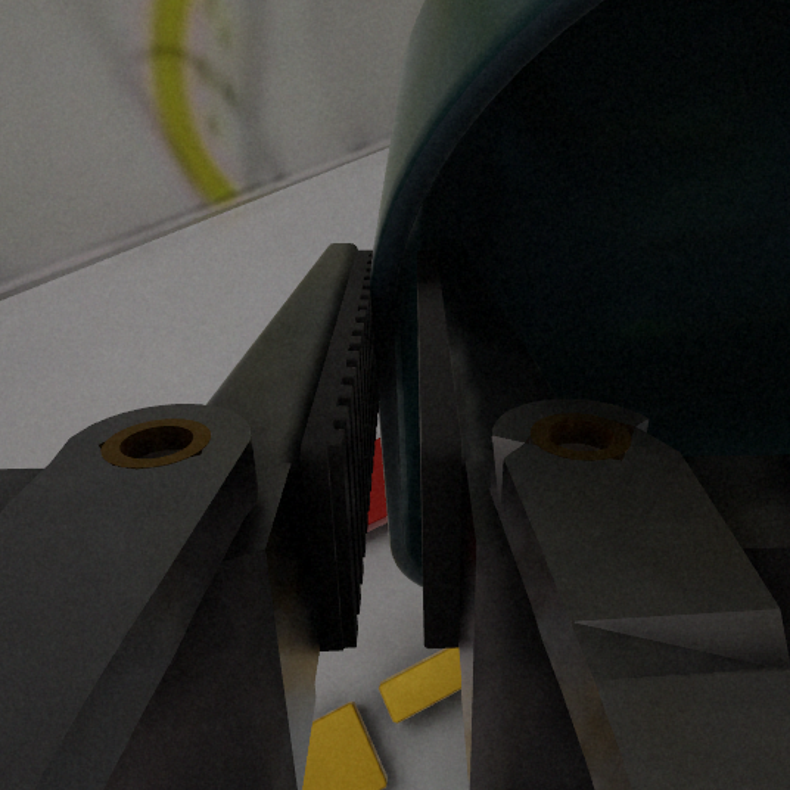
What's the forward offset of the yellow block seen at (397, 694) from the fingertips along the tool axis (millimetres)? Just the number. 57
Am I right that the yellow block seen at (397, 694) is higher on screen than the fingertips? no
